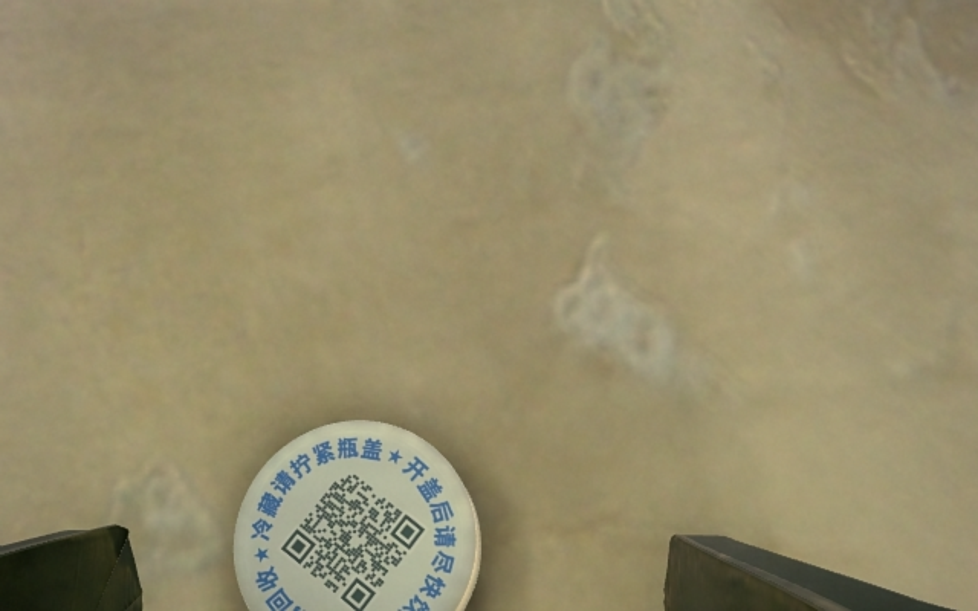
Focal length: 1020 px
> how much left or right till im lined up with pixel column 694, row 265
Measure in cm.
right by 3.8
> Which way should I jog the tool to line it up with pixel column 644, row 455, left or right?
right
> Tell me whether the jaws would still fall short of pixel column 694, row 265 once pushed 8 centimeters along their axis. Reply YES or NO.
NO
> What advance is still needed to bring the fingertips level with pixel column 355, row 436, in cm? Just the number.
2.7
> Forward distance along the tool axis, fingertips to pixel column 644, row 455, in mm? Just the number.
36
